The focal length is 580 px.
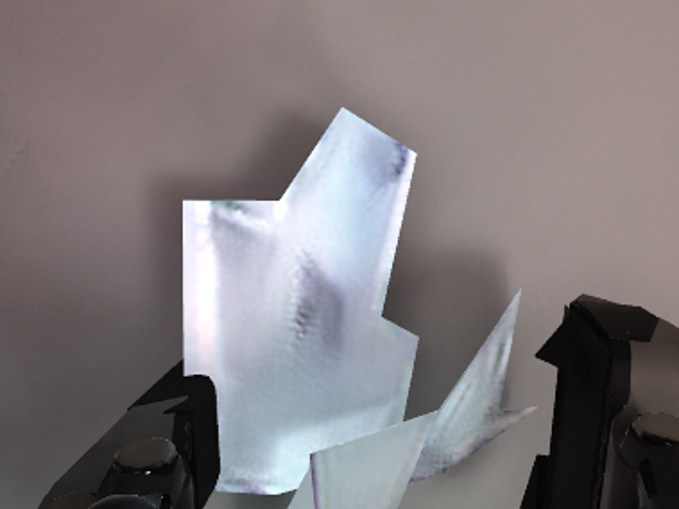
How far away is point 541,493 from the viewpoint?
123 millimetres

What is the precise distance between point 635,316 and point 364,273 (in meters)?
0.050

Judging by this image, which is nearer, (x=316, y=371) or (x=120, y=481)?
(x=120, y=481)

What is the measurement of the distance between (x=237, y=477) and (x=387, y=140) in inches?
3.04

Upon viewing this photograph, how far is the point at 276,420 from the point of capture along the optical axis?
12.3 cm

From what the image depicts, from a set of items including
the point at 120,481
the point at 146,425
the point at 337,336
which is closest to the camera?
the point at 120,481

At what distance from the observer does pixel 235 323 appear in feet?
0.376

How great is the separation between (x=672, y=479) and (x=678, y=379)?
23 millimetres

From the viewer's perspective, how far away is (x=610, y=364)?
0.091 metres

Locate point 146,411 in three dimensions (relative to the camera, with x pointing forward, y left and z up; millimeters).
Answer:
(103, 34, -27)

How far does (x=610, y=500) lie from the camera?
0.079 m

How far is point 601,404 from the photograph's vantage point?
0.298 feet

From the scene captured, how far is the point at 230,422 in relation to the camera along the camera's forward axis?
0.395 feet

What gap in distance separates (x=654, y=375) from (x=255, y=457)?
3.17 inches

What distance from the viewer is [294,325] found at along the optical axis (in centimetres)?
11.8

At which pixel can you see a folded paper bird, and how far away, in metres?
(310, 377), 0.122 metres

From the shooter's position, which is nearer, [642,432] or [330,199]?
[642,432]

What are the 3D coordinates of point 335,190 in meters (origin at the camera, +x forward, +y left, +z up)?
(0.112, 0.001, 0.012)
